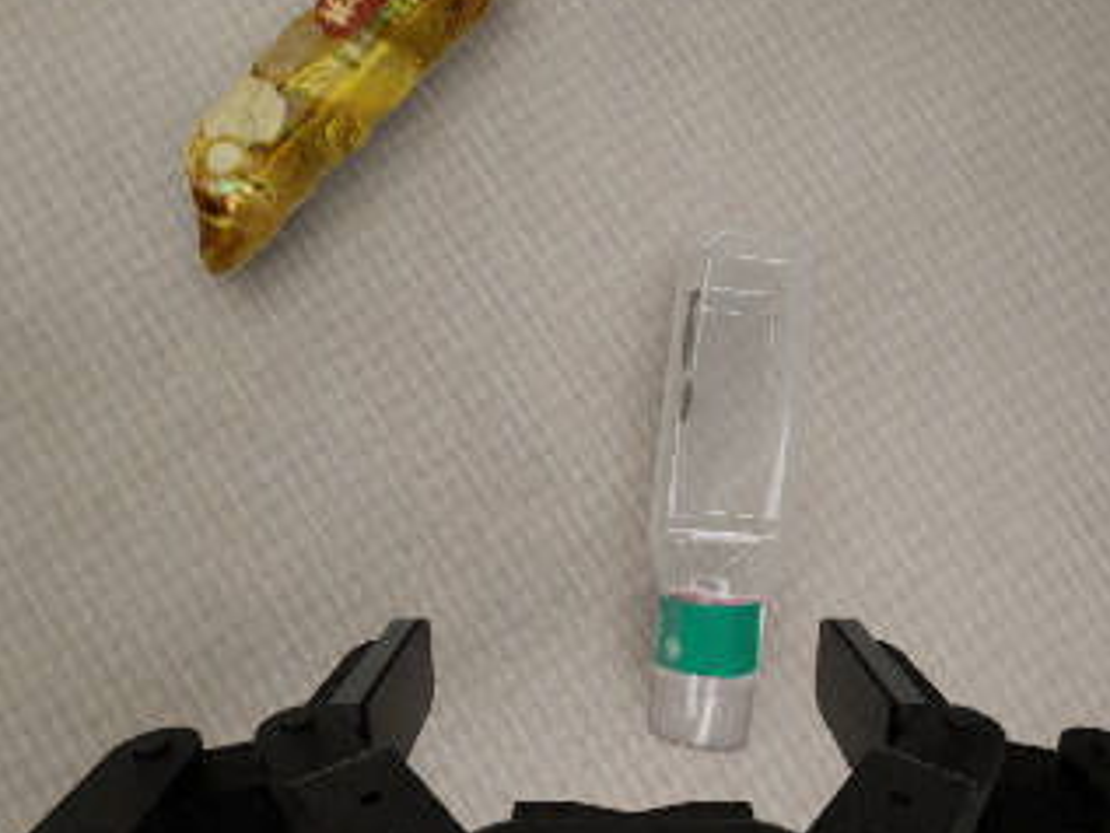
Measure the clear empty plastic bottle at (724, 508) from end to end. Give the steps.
Actual size ≈ 18.0 cm
Edge pixels: (704, 681), (757, 227)
Size in pixels = sqrt((757 - 704)^2 + (681 - 227)^2) = 457 px
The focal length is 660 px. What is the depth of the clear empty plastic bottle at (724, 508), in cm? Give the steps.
Depth = focal length * actual size / size in pixels = 660 * 18.0 / 457 = 26.0 cm
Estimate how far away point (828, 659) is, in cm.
14.0
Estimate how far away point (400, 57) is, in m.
0.305
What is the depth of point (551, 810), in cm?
8.6
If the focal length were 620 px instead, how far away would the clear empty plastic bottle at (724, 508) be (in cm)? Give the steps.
Depth = focal length * actual size / size in pixels = 620 * 18.0 / 457 = 24.4 cm
